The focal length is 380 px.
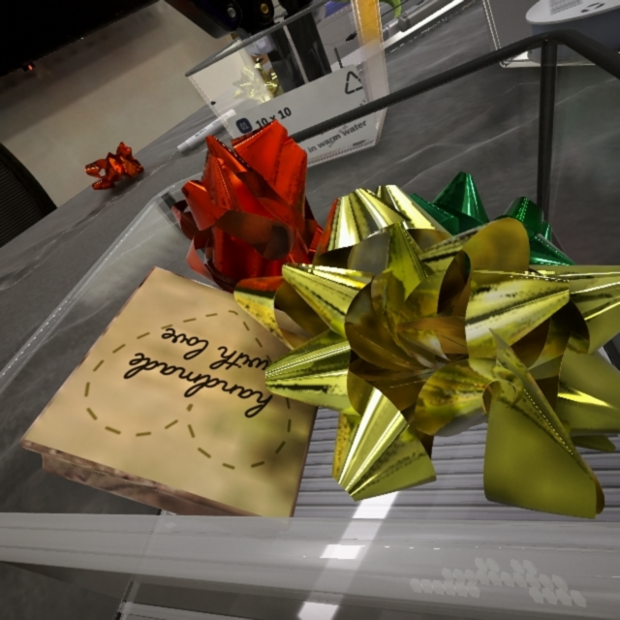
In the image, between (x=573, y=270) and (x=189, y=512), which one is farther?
(x=189, y=512)

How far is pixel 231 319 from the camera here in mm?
95

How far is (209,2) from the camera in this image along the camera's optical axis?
7.47 inches

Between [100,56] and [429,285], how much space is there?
79.72 inches

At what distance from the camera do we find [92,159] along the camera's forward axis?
1603mm

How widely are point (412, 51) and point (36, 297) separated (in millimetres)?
391

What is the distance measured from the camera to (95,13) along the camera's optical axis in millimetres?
1419

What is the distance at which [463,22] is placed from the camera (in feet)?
1.15

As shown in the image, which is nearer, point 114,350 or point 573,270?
point 573,270

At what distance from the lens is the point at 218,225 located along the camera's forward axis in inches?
4.44

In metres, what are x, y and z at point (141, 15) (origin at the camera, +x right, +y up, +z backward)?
(-0.730, 1.278, -1.638)

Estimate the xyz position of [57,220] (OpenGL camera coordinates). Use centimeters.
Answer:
(-32.3, 11.5, -48.3)

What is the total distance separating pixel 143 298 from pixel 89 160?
185.9 cm

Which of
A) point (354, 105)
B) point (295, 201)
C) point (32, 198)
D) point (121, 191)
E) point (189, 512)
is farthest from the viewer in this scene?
point (32, 198)

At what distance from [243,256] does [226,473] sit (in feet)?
0.20

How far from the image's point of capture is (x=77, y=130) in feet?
5.07

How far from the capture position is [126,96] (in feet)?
5.42
